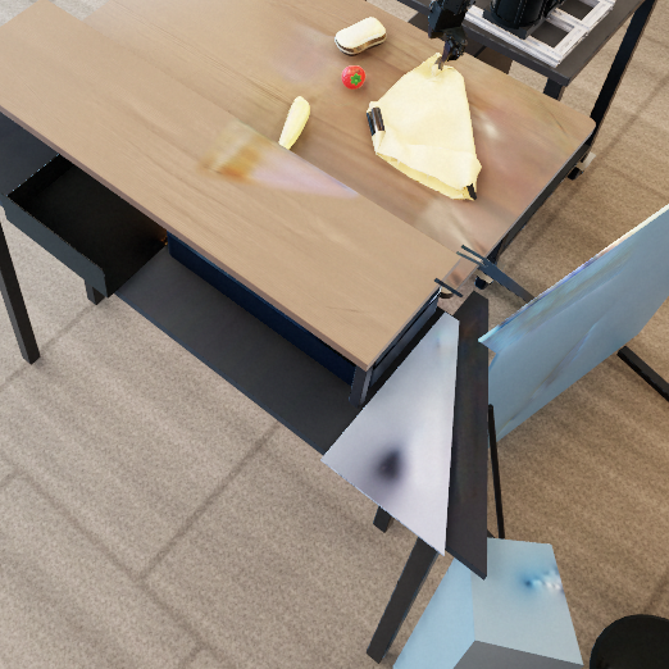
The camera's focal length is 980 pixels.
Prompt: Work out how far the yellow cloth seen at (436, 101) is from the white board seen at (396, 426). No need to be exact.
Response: 0.6 m

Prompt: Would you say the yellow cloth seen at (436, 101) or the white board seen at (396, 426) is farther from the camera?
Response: the yellow cloth

